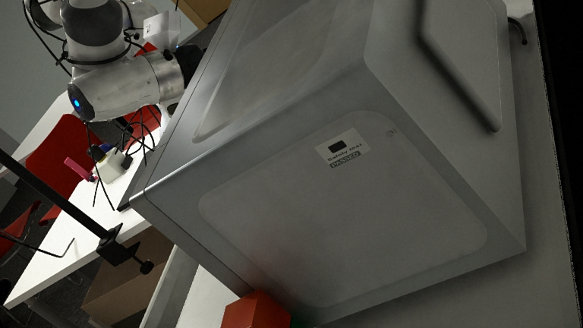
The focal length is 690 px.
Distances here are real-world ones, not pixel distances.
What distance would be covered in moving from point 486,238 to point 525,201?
99 mm

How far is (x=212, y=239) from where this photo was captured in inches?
26.40

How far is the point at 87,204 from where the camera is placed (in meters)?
2.35

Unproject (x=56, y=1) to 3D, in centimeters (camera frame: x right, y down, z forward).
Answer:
(-43.8, -30.2, 129.6)

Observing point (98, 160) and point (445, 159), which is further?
point (98, 160)

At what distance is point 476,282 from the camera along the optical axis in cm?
64.6

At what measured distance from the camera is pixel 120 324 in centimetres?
228.3

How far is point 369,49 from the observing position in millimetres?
524

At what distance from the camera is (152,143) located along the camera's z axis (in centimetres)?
221.4

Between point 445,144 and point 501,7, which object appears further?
point 501,7

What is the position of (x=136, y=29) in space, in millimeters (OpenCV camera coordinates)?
(-402, -347, 1799)

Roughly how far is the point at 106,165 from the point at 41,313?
0.54m

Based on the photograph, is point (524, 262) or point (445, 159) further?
point (524, 262)

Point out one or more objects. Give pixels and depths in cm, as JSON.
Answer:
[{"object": "pink strip", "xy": [86, 177], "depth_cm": 248.9}]

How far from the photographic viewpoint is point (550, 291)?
0.58 meters

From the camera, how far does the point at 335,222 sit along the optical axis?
0.62 m

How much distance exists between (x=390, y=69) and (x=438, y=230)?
0.505ft

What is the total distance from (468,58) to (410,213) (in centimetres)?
17.2
